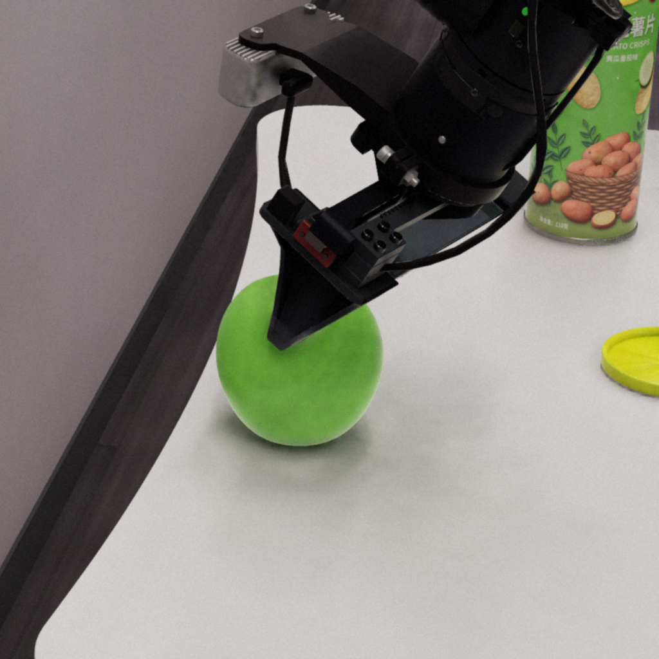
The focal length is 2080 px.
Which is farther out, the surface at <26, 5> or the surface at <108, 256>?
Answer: The surface at <108, 256>
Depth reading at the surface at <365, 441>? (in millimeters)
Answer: Approximately 991 mm
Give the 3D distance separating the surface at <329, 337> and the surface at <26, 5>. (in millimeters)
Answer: Approximately 1039 mm
